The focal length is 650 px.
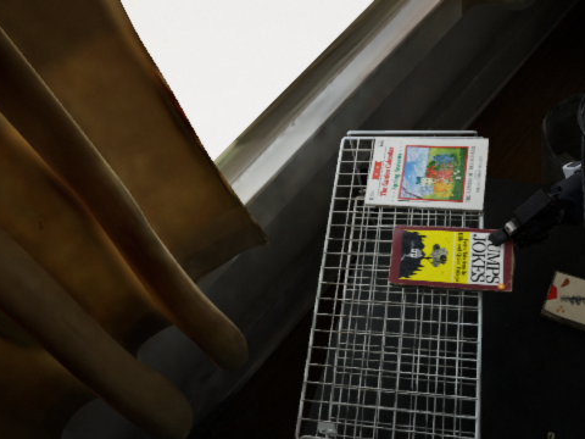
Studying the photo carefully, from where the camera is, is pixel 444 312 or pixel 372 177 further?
pixel 444 312

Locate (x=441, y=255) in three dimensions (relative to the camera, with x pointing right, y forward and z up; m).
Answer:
(0.231, 0.994, -0.055)

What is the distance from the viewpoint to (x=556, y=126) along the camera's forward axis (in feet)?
5.802

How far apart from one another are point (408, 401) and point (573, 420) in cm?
30.3

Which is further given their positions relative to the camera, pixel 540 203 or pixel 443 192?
pixel 443 192

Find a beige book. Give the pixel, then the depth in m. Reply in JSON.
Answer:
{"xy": [568, 304], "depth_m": 1.298}

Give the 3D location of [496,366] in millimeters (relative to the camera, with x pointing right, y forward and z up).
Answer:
(406, 1282, -291)

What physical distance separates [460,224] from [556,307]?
10.88 inches

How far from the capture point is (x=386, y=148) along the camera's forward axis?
113.2 cm

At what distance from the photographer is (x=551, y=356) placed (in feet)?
4.160

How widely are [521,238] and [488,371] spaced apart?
1.292ft

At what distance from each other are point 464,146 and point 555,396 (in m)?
0.523

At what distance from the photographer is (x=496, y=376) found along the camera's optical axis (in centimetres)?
127.3

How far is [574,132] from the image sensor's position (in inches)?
71.71

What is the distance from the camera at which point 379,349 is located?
4.442ft

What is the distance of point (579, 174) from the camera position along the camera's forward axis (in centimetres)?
98.6

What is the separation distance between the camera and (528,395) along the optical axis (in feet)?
4.070

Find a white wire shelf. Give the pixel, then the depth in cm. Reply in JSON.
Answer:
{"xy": [322, 427], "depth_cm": 92.3}

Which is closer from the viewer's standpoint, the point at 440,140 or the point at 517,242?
the point at 517,242
